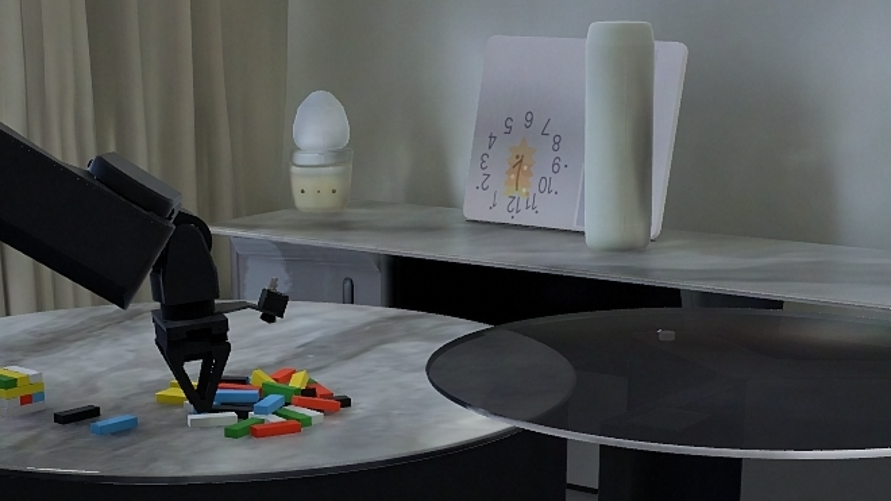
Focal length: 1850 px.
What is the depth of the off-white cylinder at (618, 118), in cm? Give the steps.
True size ≈ 33.0 cm
Edges: (617, 252), (620, 21)
Size in pixels = sqrt((620 - 617)^2 + (252 - 21)^2) = 231 px
Depth = focal length * true size / size in pixels = 1850 * 33.0 / 231 = 264.3 cm
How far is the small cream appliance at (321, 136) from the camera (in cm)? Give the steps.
True size ≈ 20.3 cm
Edges: (321, 90), (321, 211)
Size in pixels = 211 - 90 = 121 px
Depth = focal length * true size / size in pixels = 1850 * 20.3 / 121 = 310.4 cm
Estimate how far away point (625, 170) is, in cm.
271.1
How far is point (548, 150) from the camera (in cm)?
297.2
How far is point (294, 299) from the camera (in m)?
3.00
